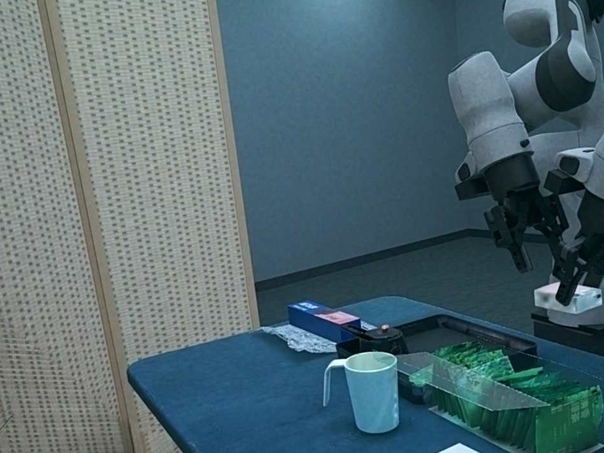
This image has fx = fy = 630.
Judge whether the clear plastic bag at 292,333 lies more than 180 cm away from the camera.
no

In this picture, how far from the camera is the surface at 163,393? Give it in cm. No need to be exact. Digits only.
117

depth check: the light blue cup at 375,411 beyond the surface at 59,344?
no

